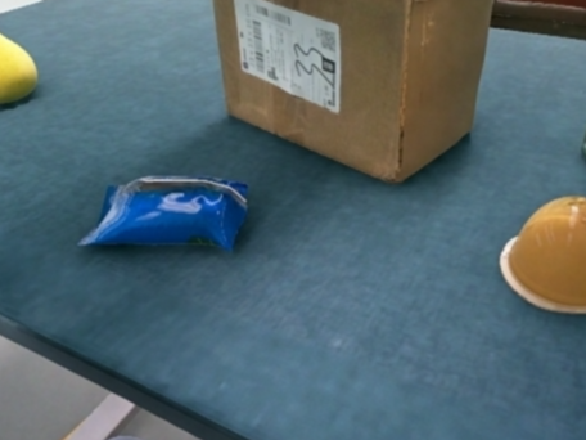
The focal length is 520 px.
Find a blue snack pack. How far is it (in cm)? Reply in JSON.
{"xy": [181, 201], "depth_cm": 37.1}
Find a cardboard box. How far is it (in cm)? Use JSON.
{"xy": [318, 40], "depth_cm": 42.1}
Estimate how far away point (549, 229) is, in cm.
32.8
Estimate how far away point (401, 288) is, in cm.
35.3
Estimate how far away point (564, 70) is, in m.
0.652
